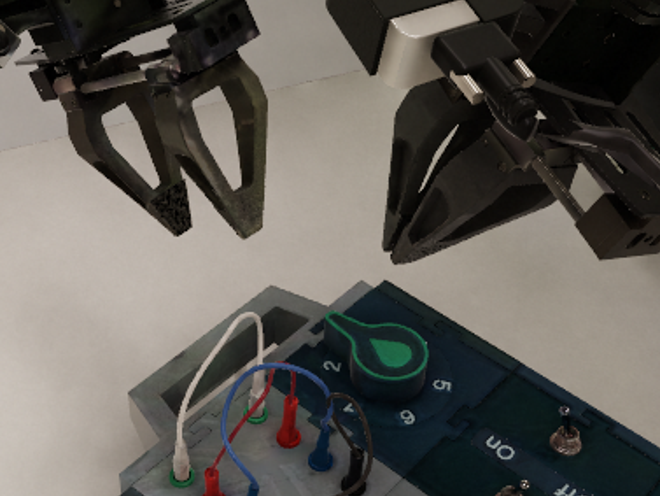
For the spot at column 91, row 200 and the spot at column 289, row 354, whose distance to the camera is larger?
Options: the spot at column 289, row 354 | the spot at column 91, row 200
the spot at column 91, row 200

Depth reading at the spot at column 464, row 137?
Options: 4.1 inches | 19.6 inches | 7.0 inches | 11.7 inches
19.6 inches

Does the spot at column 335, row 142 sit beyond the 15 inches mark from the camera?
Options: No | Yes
Yes

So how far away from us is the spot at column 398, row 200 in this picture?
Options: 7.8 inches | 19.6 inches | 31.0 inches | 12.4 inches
19.6 inches

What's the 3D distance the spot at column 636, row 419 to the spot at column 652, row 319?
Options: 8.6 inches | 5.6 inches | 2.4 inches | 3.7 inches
3.7 inches

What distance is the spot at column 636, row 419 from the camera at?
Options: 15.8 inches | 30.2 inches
30.2 inches

